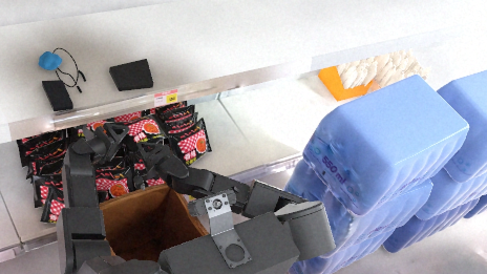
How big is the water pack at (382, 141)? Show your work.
Physical size ≈ 42.4 cm
Endpoints: (328, 188), (439, 95)
Size in the image = √((439 - 328)² + (188 - 95)²) = 145 px
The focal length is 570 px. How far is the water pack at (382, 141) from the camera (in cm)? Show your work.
Depth = focal length · physical size / size in the image = 570 · 42.4 / 145 = 166.7 cm
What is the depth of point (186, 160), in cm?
200.3
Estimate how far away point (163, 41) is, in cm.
160.3
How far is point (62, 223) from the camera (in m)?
1.391
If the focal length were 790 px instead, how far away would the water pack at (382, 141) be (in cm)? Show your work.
Depth = focal length · physical size / size in the image = 790 · 42.4 / 145 = 231.0 cm
